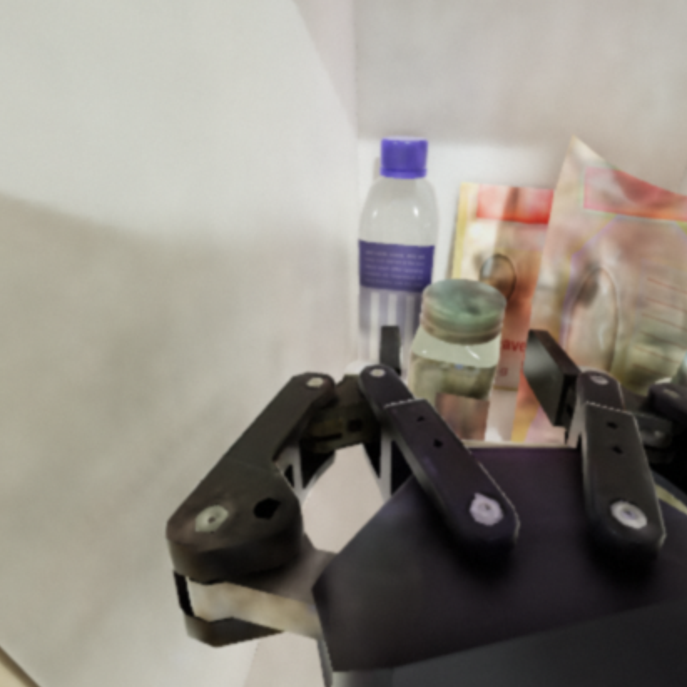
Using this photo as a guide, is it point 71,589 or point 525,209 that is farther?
point 525,209

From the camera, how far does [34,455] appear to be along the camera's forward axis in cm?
7.2

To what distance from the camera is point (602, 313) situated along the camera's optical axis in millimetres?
181

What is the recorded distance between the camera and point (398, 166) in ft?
0.734

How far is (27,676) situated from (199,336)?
6.7 cm

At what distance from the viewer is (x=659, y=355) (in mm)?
183

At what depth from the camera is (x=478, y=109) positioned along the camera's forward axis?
0.762 feet

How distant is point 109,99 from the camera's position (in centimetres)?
7.3

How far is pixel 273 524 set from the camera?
76 millimetres

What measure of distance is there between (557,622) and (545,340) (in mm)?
105

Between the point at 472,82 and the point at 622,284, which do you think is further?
the point at 472,82

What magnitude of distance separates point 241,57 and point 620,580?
15.3 centimetres

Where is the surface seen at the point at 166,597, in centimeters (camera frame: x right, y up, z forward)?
(-4.3, -6.3, 11.4)

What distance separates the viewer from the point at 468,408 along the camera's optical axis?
0.193 meters

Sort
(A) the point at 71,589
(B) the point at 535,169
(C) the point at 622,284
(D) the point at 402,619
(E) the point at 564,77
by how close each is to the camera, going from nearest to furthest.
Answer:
1. (D) the point at 402,619
2. (A) the point at 71,589
3. (C) the point at 622,284
4. (E) the point at 564,77
5. (B) the point at 535,169

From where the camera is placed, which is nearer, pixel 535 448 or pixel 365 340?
pixel 535 448

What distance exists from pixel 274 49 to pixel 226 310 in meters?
0.093

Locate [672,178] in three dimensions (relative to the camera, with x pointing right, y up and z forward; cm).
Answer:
(22.4, 11.3, 22.4)

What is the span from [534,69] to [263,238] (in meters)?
0.212

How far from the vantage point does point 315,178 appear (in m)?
0.185

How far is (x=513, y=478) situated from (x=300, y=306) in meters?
0.126

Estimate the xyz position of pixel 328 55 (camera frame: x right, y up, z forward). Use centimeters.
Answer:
(-0.6, 14.7, 18.3)

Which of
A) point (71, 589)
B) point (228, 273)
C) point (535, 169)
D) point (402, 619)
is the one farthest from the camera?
point (535, 169)
